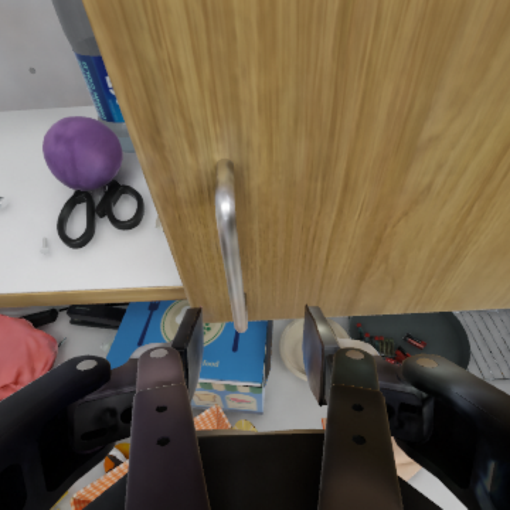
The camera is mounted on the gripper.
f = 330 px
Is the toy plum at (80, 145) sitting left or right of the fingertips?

Left

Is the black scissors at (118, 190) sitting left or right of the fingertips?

Left

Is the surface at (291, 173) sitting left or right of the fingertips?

Right

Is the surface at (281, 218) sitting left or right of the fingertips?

Right

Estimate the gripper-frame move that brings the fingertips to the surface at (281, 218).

15 mm to the right, 43 mm up, 37 mm forward

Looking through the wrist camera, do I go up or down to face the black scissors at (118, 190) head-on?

Up

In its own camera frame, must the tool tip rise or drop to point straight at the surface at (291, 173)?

Up

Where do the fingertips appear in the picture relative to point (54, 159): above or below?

Below

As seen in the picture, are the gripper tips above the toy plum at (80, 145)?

No

